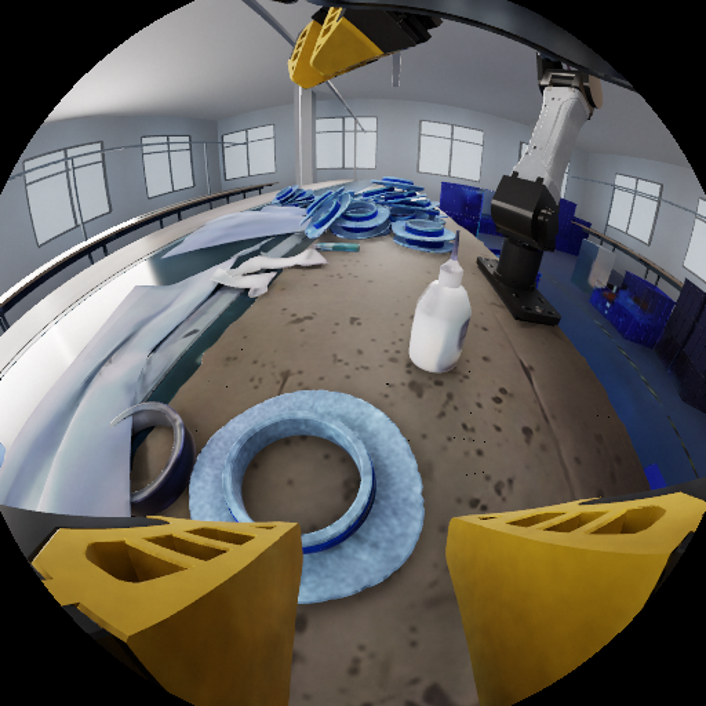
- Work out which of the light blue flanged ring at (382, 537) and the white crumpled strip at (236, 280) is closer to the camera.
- That's the light blue flanged ring.
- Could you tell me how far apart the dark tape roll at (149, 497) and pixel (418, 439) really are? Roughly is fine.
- Roughly 16 cm in a straight line.
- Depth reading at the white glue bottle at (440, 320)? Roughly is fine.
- It's 18 cm away.
